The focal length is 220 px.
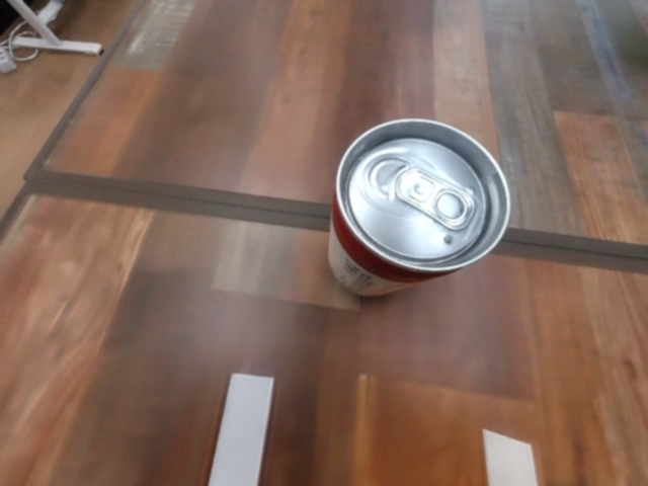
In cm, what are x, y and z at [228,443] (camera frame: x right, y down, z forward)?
(-5.1, 10.8, 11.8)

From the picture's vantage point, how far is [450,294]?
0.469 ft

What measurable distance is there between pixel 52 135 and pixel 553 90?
0.437 metres

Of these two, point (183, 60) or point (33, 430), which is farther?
point (183, 60)

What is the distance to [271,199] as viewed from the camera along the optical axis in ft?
0.537

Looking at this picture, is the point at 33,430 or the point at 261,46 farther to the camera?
the point at 261,46

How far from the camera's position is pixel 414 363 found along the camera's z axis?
0.427 ft

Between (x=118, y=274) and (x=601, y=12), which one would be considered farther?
(x=601, y=12)

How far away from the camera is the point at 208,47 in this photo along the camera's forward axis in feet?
0.713

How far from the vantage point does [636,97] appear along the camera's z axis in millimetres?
197

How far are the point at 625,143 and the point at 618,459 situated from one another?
0.227 metres

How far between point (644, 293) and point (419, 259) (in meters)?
0.200

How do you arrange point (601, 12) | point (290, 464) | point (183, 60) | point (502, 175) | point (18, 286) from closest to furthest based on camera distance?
point (502, 175)
point (290, 464)
point (18, 286)
point (183, 60)
point (601, 12)

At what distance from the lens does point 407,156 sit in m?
0.073

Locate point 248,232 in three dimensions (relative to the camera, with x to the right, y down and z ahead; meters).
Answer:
(-0.054, -0.008, 0.156)

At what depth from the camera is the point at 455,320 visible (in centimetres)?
13.8

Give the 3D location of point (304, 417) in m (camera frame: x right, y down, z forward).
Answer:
(-0.011, 0.097, 0.122)

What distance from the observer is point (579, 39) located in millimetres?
222

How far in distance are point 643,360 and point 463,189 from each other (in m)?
0.182

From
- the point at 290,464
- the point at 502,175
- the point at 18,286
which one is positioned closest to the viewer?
the point at 502,175

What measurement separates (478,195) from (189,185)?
0.183 m

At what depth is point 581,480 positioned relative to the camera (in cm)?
11.4

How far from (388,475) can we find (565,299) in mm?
151
